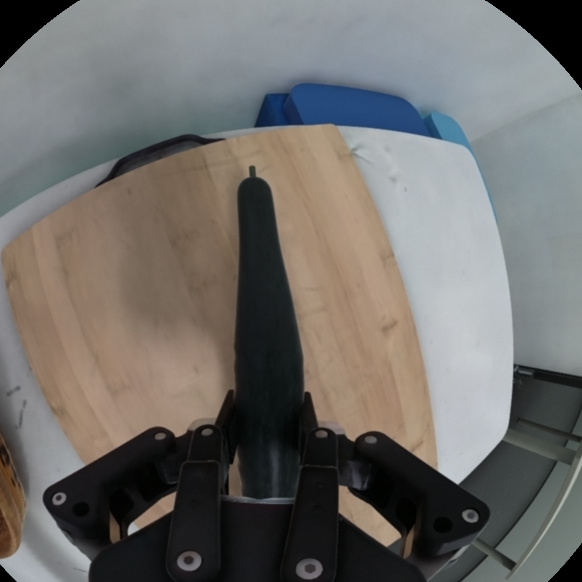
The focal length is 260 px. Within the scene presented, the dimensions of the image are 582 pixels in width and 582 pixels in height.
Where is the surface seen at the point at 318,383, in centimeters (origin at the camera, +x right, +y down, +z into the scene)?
(2.4, 7.9, 21.2)

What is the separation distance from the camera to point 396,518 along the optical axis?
5.9 cm

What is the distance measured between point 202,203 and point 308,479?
0.195 metres

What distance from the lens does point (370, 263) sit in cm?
23.4

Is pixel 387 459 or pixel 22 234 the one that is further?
pixel 22 234

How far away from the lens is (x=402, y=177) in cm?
28.2

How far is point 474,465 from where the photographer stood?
1.078 ft

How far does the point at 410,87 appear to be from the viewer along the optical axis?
1.152ft

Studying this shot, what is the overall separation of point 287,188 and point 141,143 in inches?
12.60

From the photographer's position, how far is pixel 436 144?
0.313 m

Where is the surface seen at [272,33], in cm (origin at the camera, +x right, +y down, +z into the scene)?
(-1.8, -31.5, 20.5)

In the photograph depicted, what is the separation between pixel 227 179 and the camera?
19.7 centimetres

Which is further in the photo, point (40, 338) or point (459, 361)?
point (459, 361)

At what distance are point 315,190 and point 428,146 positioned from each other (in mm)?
237

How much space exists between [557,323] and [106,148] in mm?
1149

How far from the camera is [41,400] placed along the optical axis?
0.147 metres
